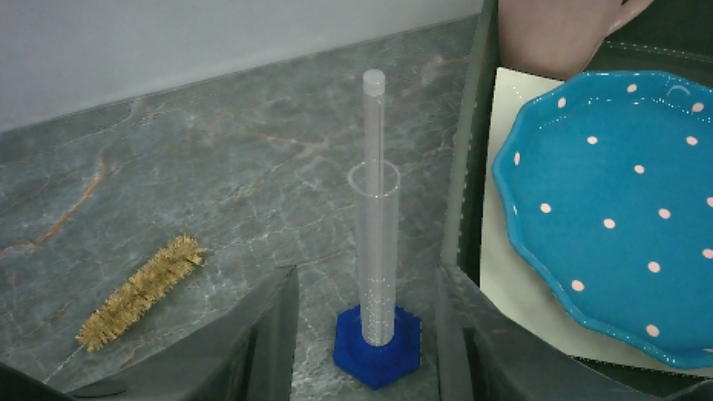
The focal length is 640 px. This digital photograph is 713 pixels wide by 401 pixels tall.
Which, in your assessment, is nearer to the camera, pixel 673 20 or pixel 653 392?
pixel 653 392

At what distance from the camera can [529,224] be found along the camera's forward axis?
1.186 ft

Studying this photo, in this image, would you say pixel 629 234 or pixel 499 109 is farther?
pixel 499 109

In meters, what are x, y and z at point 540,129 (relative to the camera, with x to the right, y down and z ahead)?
(0.116, -0.045, 0.399)

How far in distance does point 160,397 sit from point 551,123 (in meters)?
0.369

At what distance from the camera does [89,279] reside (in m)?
0.417

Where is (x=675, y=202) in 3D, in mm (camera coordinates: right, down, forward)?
(190, 1, 375)

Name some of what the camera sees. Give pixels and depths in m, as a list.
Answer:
- brown test tube brush (129, 300): 0.391 m
- clear graduated cylinder (381, 339): 0.357 m
- thin translucent rod (371, 106): 0.213 m

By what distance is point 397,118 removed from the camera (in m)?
0.490

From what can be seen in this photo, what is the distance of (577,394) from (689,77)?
508mm

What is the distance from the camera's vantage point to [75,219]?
445 millimetres

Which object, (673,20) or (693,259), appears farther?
(673,20)

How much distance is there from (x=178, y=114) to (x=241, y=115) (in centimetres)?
5.0

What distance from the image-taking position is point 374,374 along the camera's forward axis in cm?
36.7

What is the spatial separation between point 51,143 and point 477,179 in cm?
32.0

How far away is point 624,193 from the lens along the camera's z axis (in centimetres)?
37.8

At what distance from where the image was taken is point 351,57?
531mm

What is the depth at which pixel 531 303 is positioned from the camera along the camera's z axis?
1.211 feet
